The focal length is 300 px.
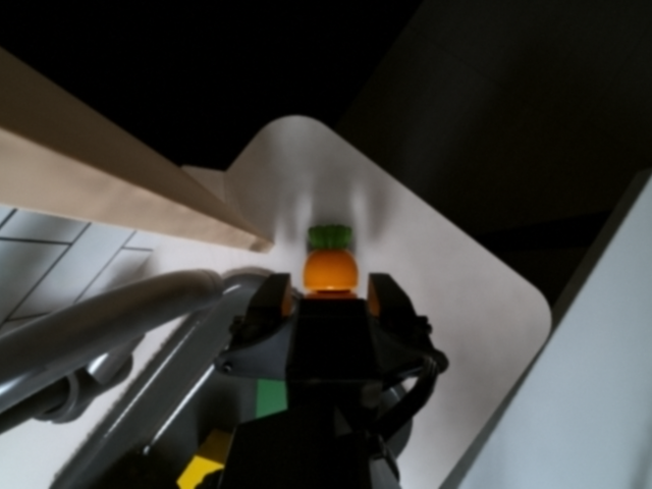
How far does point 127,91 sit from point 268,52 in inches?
15.53

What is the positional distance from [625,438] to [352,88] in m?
0.838

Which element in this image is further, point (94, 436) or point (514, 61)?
point (514, 61)

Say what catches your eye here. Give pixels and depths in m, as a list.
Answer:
- orange carrot [336, 279]: 0.185 m

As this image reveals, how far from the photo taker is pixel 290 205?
8.91 inches

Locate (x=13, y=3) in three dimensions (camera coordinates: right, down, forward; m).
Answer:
(-0.667, -0.515, 0.636)

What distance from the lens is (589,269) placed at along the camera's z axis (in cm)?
34.3

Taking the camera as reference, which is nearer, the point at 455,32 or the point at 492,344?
the point at 492,344

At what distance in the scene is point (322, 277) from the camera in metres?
0.186

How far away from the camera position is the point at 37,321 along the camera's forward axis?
0.092 meters

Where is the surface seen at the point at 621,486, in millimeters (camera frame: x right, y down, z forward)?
(321, 262, 323)

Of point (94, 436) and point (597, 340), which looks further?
point (597, 340)

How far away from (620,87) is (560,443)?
38.75 inches

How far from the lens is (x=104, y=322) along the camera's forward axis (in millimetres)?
97

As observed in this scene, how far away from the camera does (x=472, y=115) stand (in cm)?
80.9

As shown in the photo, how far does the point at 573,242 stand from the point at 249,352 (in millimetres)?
543

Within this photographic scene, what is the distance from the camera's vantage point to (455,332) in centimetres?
22.1

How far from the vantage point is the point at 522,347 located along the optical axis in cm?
22.0
